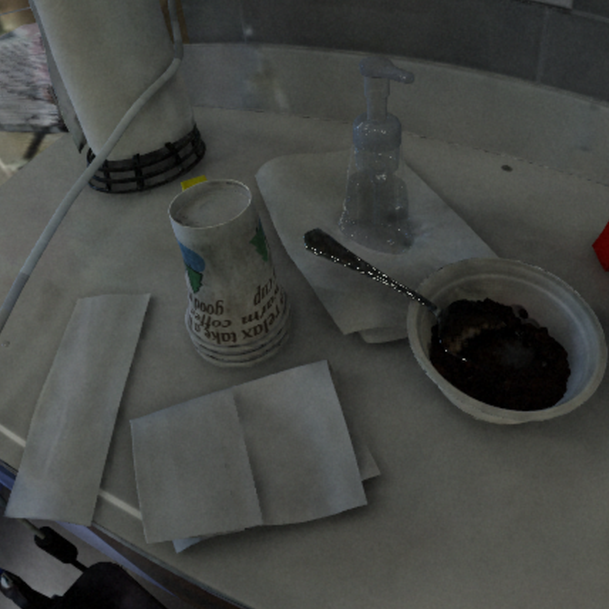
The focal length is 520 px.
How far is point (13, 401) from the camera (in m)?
0.437
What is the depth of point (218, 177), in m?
0.617
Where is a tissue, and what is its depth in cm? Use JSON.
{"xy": [258, 438], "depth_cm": 37.6}
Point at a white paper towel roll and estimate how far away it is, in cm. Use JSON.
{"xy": [115, 22], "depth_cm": 45.6}
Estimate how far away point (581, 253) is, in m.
0.477
